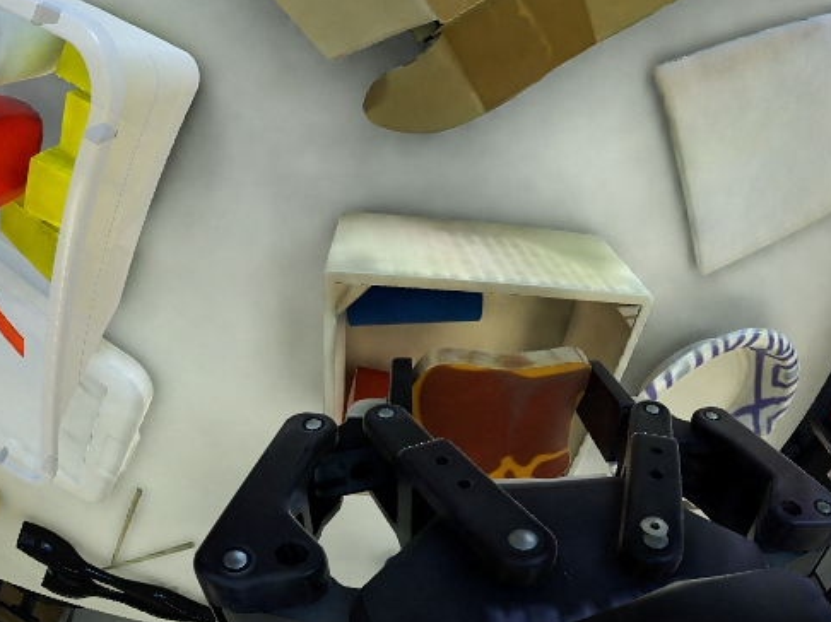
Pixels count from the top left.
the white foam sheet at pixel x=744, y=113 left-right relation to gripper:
Right.
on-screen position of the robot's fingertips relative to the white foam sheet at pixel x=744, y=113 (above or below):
Below.
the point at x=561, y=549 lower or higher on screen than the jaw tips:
Lower.
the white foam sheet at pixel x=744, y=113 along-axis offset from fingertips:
0.04 meters.
